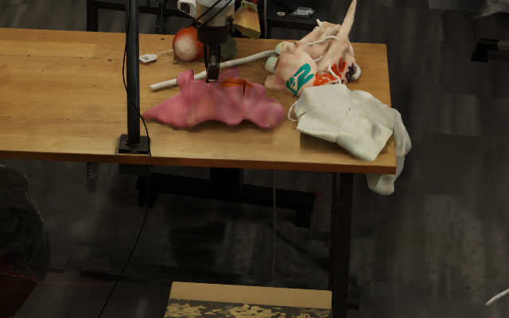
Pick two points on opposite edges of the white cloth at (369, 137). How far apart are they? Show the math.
Real size: about 28.6 cm
Endpoints: (306, 87), (403, 165)
Size in the image = sqrt((403 - 306)^2 + (165 - 87)^2) = 124 px
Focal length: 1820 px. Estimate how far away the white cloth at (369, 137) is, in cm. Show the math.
Depth = focal length * real size / size in the image = 1820 * 28.6 / 124 = 419.8 cm
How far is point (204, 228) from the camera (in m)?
5.385
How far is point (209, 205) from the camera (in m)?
5.494
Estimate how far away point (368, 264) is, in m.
5.254
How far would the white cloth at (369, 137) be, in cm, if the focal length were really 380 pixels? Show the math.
Depth = focal length * real size / size in the image = 380 * 28.6 / 124 = 87.6 cm
